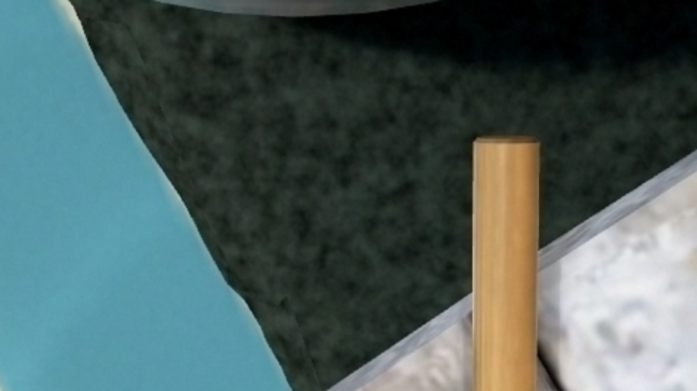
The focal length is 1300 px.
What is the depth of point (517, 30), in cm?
50.4
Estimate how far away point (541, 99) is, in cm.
50.9
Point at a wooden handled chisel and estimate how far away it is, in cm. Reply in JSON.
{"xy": [510, 384], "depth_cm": 24.6}
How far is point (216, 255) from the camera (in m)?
0.536
